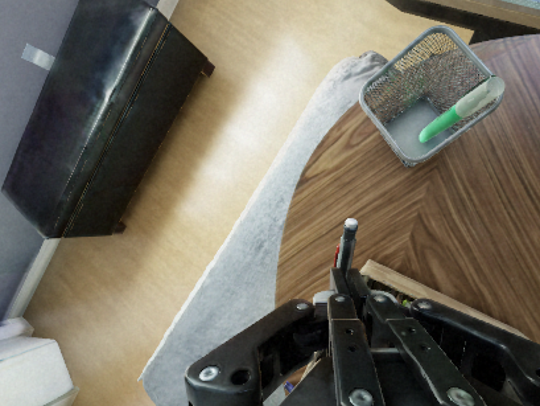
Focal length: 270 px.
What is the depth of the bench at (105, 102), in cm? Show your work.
Physical size ~ 119.7 cm
Opposite edges: (35, 229), (158, 10)
Size in pixels = sqrt((158 - 35)**2 + (229 - 10)**2) = 251 px
Distance = focal length * physical size / size in pixels = 270 * 119.7 / 251 = 128.8 cm
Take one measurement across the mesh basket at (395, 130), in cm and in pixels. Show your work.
Physical size ~ 9.9 cm
Opposite edges: (398, 53), (460, 134)
Size in pixels = sqrt((460 - 398)**2 + (134 - 53)**2) = 102 px
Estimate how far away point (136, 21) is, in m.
1.105
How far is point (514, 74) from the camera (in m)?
0.319
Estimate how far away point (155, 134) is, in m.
1.459
